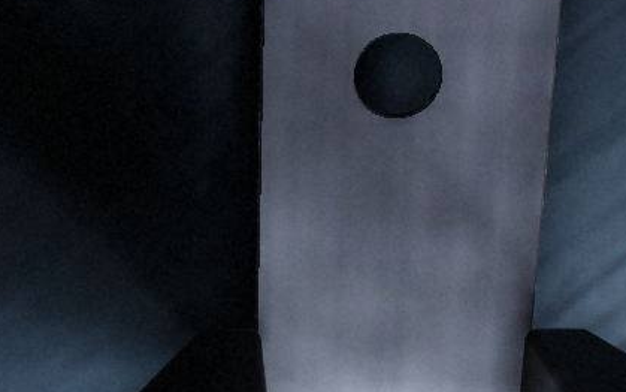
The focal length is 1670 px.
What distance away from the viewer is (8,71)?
108mm

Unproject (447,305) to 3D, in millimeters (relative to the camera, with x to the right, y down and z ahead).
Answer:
(9, 7, 107)

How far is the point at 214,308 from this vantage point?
0.381ft

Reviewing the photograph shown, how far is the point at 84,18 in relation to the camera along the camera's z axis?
107mm

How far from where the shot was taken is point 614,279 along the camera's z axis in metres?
0.12

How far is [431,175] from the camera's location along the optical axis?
104mm

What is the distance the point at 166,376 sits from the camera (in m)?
0.10

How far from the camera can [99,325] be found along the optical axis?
11.6 centimetres

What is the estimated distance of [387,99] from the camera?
0.11 meters

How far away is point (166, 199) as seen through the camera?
4.43 inches

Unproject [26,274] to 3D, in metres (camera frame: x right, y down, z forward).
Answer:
(-0.020, 0.005, 0.114)

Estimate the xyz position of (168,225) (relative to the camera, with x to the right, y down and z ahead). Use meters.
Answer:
(-0.010, 0.002, 0.113)
